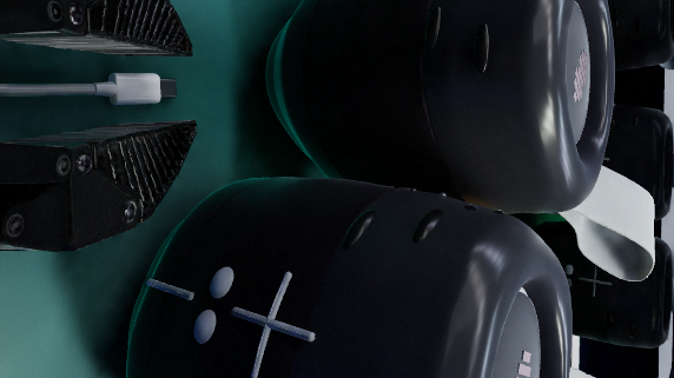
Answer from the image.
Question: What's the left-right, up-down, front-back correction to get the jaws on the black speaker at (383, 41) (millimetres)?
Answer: right 81 / up 17 / forward 12

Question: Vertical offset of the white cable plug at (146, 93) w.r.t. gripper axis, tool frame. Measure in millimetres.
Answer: down 2

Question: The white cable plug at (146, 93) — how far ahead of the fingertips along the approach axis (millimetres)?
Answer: 7

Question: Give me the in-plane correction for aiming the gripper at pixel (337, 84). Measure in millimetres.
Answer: right 62 / up 2

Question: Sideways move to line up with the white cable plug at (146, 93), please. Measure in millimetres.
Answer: left 9

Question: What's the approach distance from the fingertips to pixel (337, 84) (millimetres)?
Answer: 22

